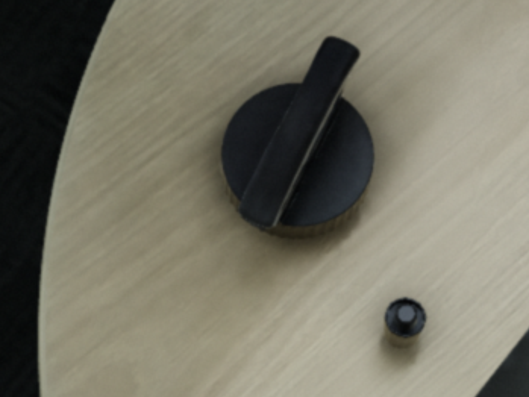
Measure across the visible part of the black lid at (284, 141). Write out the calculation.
Physical size ~ 6.6 cm
Opposite edges: (221, 151), (368, 130)
Apparent size = sqrt((368 - 221)**2 + (151 - 130)**2) = 148 px
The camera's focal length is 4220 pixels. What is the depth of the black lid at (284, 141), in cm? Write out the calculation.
Distance = focal length * physical size / apparent size = 4220 * 6.6 / 148 = 188.2 cm
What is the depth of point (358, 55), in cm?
185.2
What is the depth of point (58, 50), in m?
2.625
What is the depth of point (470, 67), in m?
1.914
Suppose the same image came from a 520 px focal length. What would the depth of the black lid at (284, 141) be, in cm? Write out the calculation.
Distance = focal length * physical size / apparent size = 520 * 6.6 / 148 = 23.2 cm
